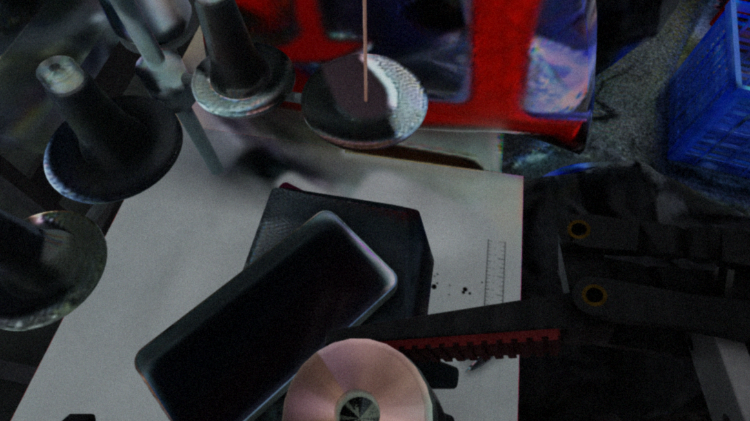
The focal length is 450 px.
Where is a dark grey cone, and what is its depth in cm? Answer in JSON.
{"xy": [24, 267], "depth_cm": 36.8}
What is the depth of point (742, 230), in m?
0.112
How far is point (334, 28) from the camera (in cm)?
52.5
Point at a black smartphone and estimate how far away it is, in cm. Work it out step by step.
Pixel: (213, 370)
Edges: (165, 414), (359, 238)
Size in the image = sqrt((359 - 165)^2 + (414 - 238)^2) = 262 px
Real size ≈ 16.2 cm
Distance = focal length * real size / size in the image = 450 * 16.2 / 262 = 27.8 cm
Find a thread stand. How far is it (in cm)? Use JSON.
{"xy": [364, 93], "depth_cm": 44.1}
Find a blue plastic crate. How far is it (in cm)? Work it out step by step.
Pixel: (721, 143)
Edges: (722, 171), (727, 2)
Size in the image = sqrt((727 - 722)^2 + (171 - 2)^2) = 169 px
Real size ≈ 55.5 cm
Distance = focal length * real size / size in the image = 450 * 55.5 / 169 = 147.8 cm
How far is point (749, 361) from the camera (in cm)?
10.4
